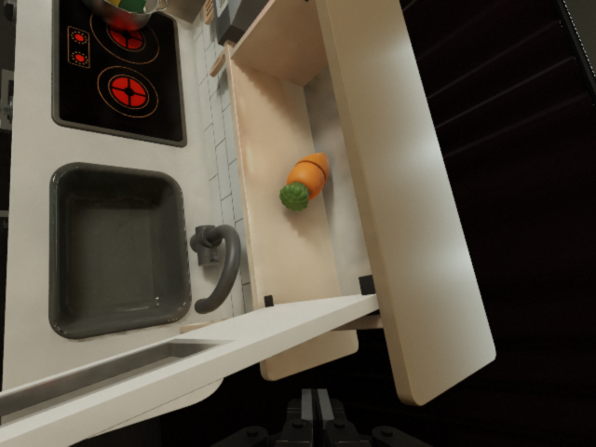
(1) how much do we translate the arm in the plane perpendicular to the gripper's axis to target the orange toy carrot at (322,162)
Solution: 17 mm to the right and 179 mm up
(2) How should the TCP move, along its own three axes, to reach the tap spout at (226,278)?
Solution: 99 mm to the left, 52 mm up and 247 mm forward
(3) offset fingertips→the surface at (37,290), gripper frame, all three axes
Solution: 327 mm to the left, 40 mm up and 232 mm forward
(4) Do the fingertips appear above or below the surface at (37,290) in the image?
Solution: below
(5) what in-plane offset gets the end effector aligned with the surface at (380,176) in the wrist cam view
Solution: 47 mm to the right and 135 mm up
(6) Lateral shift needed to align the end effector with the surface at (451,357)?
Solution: 92 mm to the right
